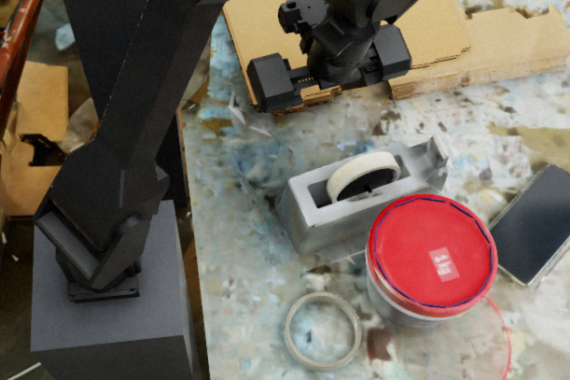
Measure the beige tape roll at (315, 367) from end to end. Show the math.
Physical size ~ 8.4 cm
Opposite edges: (285, 319), (359, 344)
Size in the image = sqrt((359 - 285)**2 + (344 - 319)**2) = 78 px
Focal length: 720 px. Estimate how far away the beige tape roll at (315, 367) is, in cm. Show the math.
Distance from the camera = focal length * physical size / size in the image = 720 * 8.4 / 78 = 77.5 cm
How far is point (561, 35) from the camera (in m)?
0.996
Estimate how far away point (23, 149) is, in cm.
174.2
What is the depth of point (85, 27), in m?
1.096
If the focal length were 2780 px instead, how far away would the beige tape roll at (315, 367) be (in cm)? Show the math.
Distance from the camera = focal length * physical size / size in the image = 2780 * 8.4 / 78 = 299.4 cm
